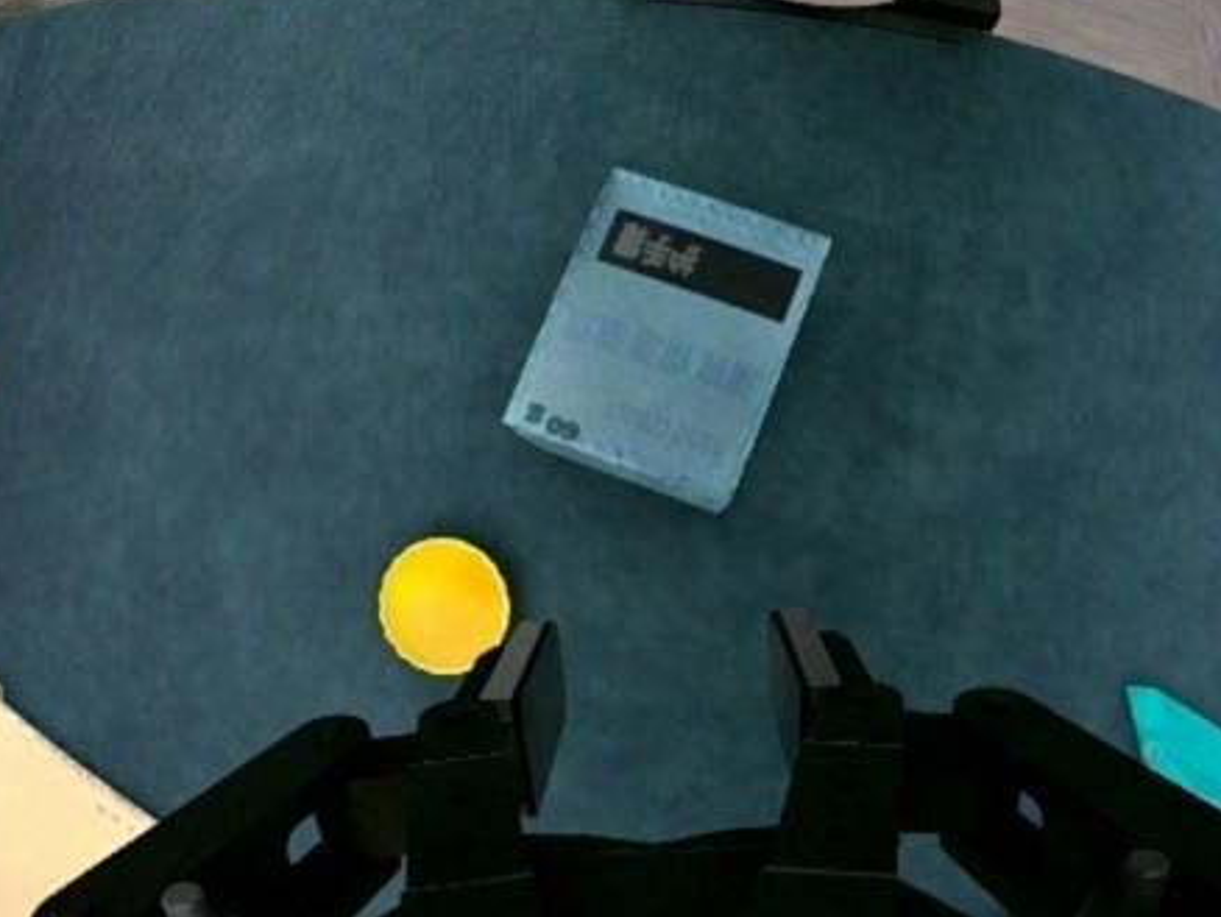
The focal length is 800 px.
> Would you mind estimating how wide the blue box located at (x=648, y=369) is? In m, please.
0.069 m.
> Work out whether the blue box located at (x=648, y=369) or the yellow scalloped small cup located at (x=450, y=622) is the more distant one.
The yellow scalloped small cup.
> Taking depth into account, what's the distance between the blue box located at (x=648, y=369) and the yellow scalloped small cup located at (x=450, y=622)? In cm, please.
12.9 cm.
